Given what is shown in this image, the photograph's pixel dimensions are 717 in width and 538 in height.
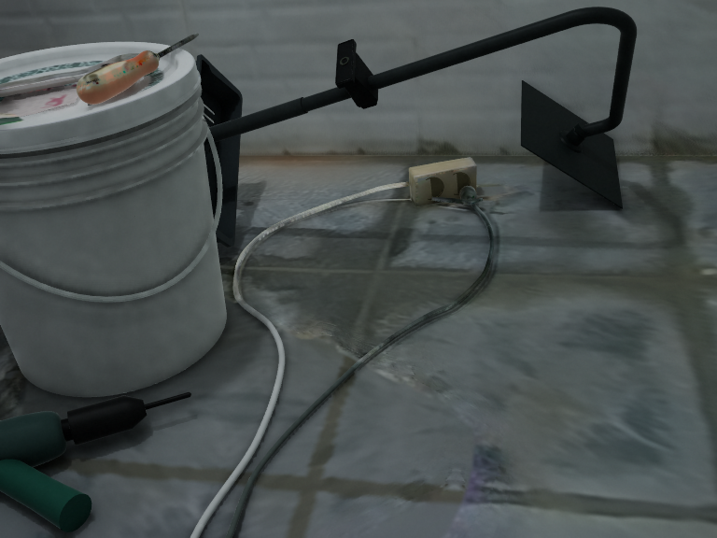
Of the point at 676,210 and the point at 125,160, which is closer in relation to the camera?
the point at 125,160

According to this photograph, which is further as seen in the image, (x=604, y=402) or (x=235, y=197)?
(x=235, y=197)

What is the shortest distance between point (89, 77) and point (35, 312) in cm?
26.2

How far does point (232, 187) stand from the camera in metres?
1.26

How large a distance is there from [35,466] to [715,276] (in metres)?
0.86

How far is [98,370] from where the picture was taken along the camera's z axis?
0.93 meters

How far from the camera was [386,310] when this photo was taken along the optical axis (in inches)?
41.82

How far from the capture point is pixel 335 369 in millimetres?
965

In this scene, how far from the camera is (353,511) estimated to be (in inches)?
30.56

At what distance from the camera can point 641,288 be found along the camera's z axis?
1059mm

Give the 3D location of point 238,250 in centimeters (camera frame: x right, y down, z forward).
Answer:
(-18.1, -2.7, 123.1)

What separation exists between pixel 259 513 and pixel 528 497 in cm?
25.8

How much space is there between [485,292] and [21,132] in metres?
0.60

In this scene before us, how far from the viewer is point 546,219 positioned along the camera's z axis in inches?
48.78

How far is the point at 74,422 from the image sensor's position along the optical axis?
0.85 metres

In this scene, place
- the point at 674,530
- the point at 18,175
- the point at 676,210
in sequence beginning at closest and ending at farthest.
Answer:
the point at 674,530
the point at 18,175
the point at 676,210

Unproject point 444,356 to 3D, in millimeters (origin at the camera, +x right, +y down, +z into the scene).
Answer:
(103, 104, 970)

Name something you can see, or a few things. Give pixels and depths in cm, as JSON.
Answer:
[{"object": "dark cable", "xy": [468, 197], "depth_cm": 127.6}, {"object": "black fixture", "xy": [594, 167], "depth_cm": 127.6}, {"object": "white cable", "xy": [280, 376], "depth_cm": 94.9}, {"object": "orange striped screwdriver", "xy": [117, 76], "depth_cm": 85.3}, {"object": "green power drill", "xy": [30, 440], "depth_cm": 83.2}, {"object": "beige power socket block", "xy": [444, 176], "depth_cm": 128.9}]
